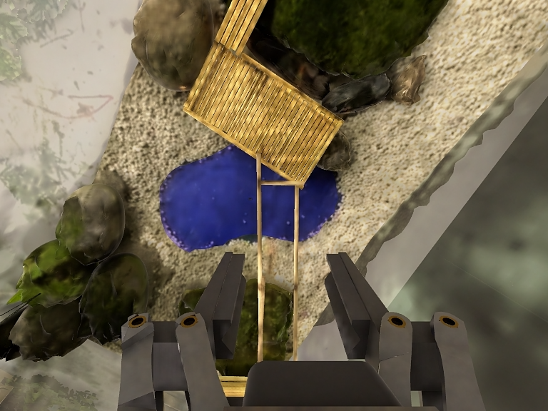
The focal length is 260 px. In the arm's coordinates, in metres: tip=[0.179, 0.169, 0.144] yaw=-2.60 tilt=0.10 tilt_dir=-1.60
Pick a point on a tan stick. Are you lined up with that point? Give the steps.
Tan stick: at (260, 311)
Where the gripper would land: (276, 225)
Error right in the image ≈ -0.016 m
Error up in the image ≈ -0.049 m
Image right, in the arm's axes = (cos(yaw), sin(yaw)) = (cos(-2.60), sin(-2.60)) = (-0.857, -0.516)
Image up, in the arm's axes = (-sin(yaw), cos(yaw)) = (0.516, -0.857)
Move = error right · image right + error up · image up = -0.016 · (-0.857, -0.516) + (-0.049) · (0.516, -0.857) = (-0.012, 0.050) m
Target = tip + move = (0.179, 0.169) + (-0.012, 0.050) = (0.167, 0.219) m
Distance to move = √((-0.012)² + 0.050²) = 0.051 m
Lined up (within 0.02 m)? 0.051 ≥ 0.02, so no
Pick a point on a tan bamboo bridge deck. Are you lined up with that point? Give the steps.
Tan bamboo bridge deck: at (255, 105)
Where the gripper would land: (276, 225)
Error right in the image ≈ -0.018 m
Error up in the image ≈ 0.101 m
Image right, in the arm's axes = (cos(yaw), sin(yaw)) = (cos(-2.60), sin(-2.60)) = (-0.857, -0.516)
Image up, in the arm's axes = (-sin(yaw), cos(yaw)) = (0.516, -0.857)
Move = error right · image right + error up · image up = -0.018 · (-0.857, -0.516) + 0.101 · (0.516, -0.857) = (0.068, -0.077) m
Target = tip + move = (0.179, 0.169) + (0.068, -0.077) = (0.247, 0.092) m
Distance to move = √(0.068² + (-0.077)²) = 0.103 m
Lined up (within 0.02 m)? 0.103 ≥ 0.02, so no
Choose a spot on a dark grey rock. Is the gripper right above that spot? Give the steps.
Dark grey rock: at (369, 85)
Where the gripper would land: (276, 225)
Error right in the image ≈ 0.062 m
Error up in the image ≈ 0.115 m
Image right, in the arm's axes = (cos(yaw), sin(yaw)) = (cos(-2.60), sin(-2.60)) = (-0.857, -0.516)
Image up, in the arm's axes = (-sin(yaw), cos(yaw)) = (0.516, -0.857)
Move = error right · image right + error up · image up = 0.062 · (-0.857, -0.516) + 0.115 · (0.516, -0.857) = (0.006, -0.131) m
Target = tip + move = (0.179, 0.169) + (0.006, -0.131) = (0.185, 0.038) m
Distance to move = √(0.006² + (-0.131)²) = 0.131 m
Lined up (within 0.02 m)? 0.131 ≥ 0.02, so no
